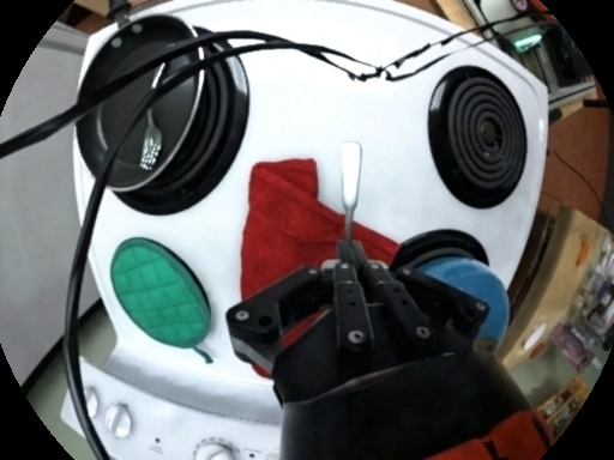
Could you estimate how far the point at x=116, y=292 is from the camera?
Roughly 273 millimeters.
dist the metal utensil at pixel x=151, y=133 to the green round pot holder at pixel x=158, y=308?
Roughly 238 millimeters.
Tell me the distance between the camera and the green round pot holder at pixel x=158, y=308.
Roughly 266 millimeters.
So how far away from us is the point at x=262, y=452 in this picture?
Roughly 186 millimeters.
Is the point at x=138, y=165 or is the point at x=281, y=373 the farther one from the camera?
The point at x=138, y=165.
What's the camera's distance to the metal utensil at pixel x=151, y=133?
Roughly 195 millimeters.
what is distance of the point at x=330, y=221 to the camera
Roughly 238 millimeters.
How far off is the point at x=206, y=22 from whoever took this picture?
Roughly 163 millimeters.
